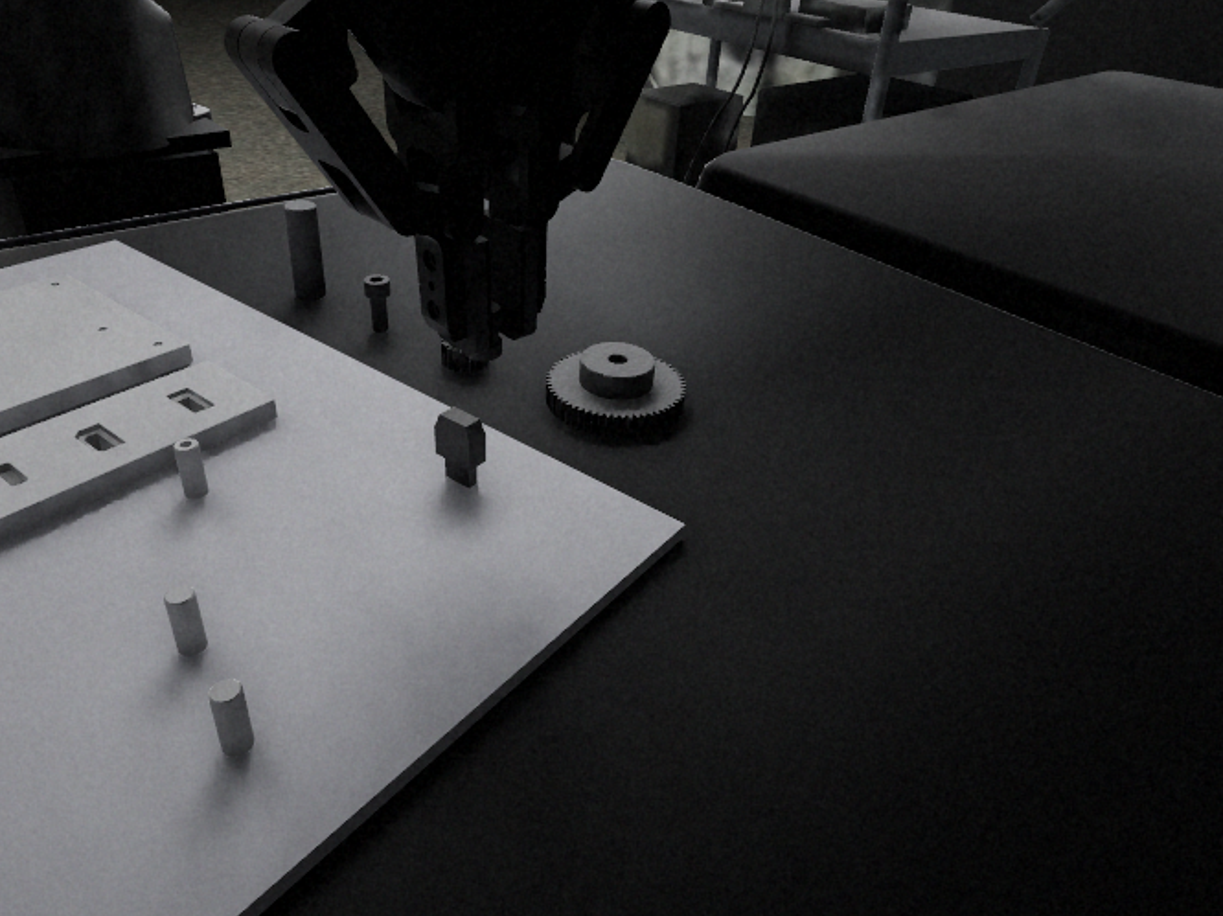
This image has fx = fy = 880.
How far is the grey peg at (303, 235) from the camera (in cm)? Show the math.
True size: about 5.0 cm
Edge pixels: (299, 200), (311, 299)
Size in pixels = sqrt((311 - 299)^2 + (299 - 200)^2) = 100 px
Depth = focal length * true size / size in pixels = 880 * 5.0 / 100 = 44.0 cm
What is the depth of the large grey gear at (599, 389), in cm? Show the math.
True size: about 6.1 cm
Edge pixels: (546, 389), (685, 389)
Size in pixels = 685 - 546 = 139 px
Depth = focal length * true size / size in pixels = 880 * 6.1 / 139 = 38.6 cm
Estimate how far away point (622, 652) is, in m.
0.269
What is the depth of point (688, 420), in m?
0.386
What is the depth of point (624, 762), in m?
0.236
